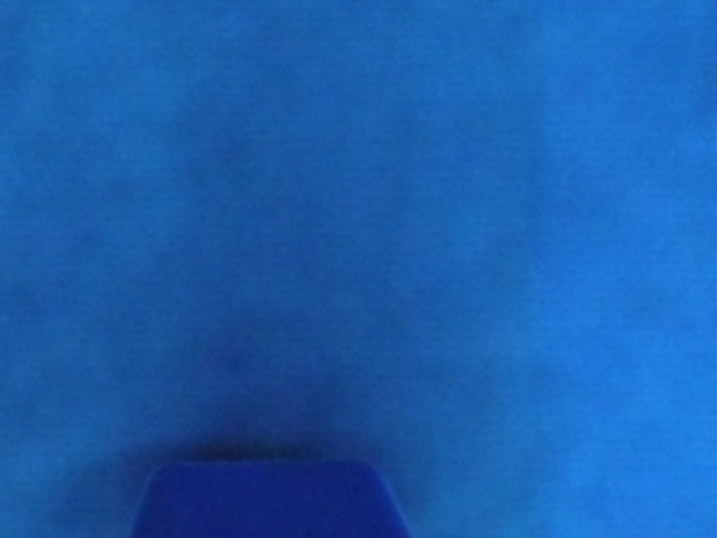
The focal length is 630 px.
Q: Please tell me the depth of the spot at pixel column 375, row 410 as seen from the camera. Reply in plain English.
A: 14.5 cm from the camera.
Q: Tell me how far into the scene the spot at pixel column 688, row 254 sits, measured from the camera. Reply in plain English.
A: I'd say 15.2 cm.
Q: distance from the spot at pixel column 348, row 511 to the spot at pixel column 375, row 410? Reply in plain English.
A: Estimated: 4.0 cm.
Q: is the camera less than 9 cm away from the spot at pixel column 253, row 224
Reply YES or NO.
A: NO
